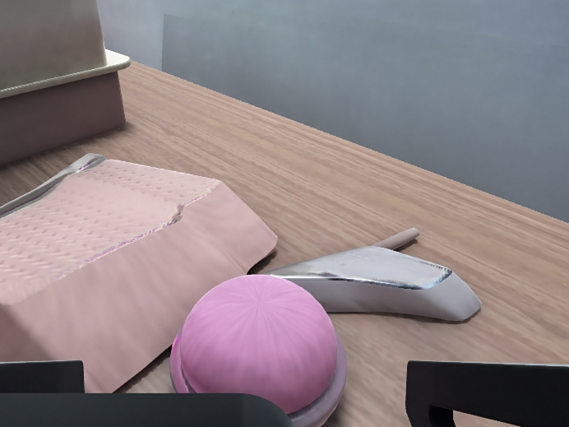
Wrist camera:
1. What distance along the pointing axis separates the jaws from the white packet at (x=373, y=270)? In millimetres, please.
96 mm.
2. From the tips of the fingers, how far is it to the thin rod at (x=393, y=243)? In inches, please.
6.2 in.
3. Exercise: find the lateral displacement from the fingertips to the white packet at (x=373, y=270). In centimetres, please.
Right: 6.2 cm.
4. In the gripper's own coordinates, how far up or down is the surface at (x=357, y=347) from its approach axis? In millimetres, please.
Down: 18 mm.
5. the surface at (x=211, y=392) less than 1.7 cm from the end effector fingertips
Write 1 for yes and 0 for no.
0
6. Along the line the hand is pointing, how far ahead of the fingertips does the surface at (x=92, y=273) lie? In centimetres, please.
7.2 cm.
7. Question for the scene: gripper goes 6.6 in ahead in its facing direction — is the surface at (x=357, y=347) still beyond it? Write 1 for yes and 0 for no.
0
